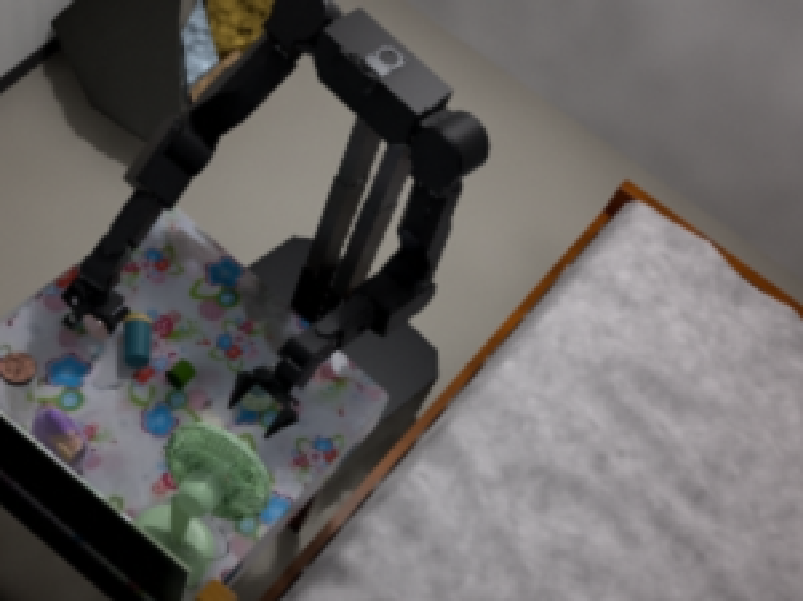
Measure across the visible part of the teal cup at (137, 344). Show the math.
Physical size ≈ 11.7 cm
Opposite edges: (137, 315), (137, 367)
Size in the image = 367 − 315 = 52 px
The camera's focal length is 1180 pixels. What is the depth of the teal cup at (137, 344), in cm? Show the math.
Distance from the camera = focal length × physical size ÷ size in the image = 1180 × 11.7 ÷ 52 = 265.5 cm
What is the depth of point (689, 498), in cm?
304.1
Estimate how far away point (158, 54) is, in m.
3.808
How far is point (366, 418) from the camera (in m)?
2.658
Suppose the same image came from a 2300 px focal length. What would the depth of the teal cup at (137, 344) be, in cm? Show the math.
Distance from the camera = focal length × physical size ÷ size in the image = 2300 × 11.7 ÷ 52 = 517.5 cm
